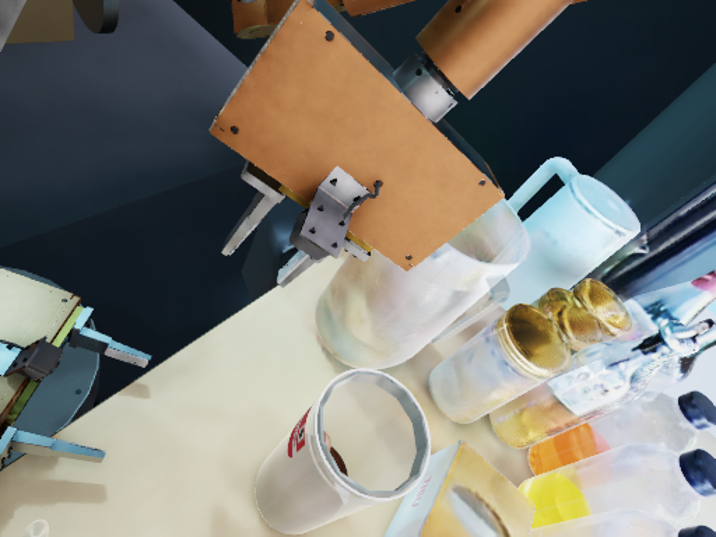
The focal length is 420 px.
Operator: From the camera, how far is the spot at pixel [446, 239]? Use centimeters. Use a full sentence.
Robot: From the lens, the spot at pixel [446, 239] is about 27.7 cm away.
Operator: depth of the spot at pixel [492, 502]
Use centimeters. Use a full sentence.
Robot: Looking through the camera, the spot at pixel [492, 502] is about 44.0 cm away.
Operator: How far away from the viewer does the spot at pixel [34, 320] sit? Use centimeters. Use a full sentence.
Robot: The camera is separated from the spot at pixel [34, 320] by 37.0 cm.
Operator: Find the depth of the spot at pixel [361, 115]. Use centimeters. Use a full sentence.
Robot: Looking through the camera, the spot at pixel [361, 115] is about 22.1 cm away.
